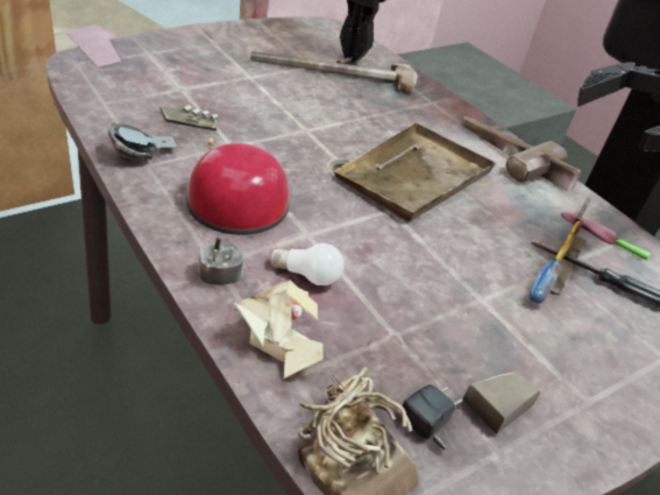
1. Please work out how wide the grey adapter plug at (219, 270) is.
Just about 2 inches.
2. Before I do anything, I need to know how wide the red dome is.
That'd be about 6 inches.
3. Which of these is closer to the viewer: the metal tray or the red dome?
That would be the red dome.
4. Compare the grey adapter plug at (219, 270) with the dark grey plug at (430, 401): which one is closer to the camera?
Closer: the dark grey plug
